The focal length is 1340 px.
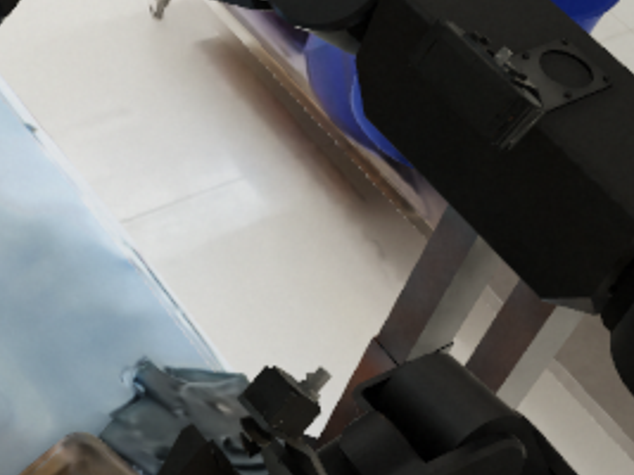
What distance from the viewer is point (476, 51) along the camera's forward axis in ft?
2.927

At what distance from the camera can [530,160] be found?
3.136 feet

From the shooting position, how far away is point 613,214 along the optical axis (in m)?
0.917

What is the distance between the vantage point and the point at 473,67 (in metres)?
0.889

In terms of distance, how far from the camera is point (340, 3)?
103.8 cm

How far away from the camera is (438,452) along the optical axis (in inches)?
26.64

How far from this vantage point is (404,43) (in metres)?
1.011

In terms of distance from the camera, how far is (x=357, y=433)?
0.676 m

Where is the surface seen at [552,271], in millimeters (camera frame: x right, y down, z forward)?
(163, 24, 975)

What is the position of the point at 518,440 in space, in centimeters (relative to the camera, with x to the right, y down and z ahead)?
(9.9, 10.1, 68.5)

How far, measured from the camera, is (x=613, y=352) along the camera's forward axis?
0.964 m
